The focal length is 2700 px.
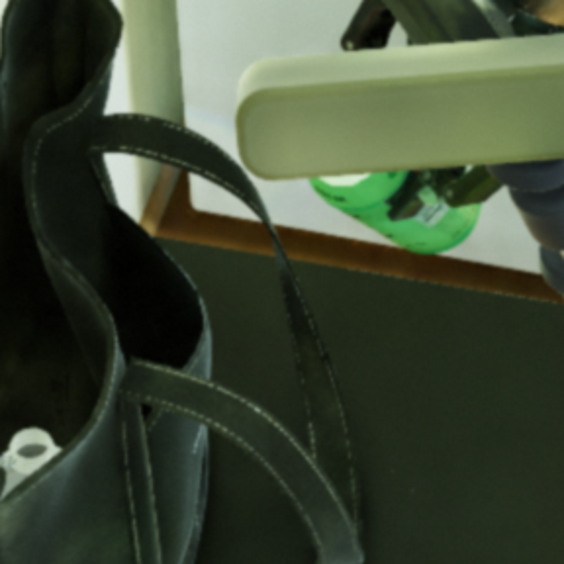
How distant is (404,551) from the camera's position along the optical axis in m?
1.82

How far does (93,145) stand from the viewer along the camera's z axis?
1.71 meters

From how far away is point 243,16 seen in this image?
2403mm

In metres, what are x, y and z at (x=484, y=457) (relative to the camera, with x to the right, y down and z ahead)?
(0.141, 0.122, 1.878)

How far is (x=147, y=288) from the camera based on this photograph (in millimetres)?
1798

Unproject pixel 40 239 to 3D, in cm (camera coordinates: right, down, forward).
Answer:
(-14.5, -2.5, 161.6)

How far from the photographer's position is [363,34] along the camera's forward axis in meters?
1.57

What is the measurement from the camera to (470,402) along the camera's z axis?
6.275ft

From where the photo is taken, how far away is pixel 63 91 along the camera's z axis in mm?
1831

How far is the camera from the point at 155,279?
5.810 feet

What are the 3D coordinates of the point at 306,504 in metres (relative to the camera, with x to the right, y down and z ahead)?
(0.015, 0.134, 1.622)

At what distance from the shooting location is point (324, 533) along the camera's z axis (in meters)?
1.65
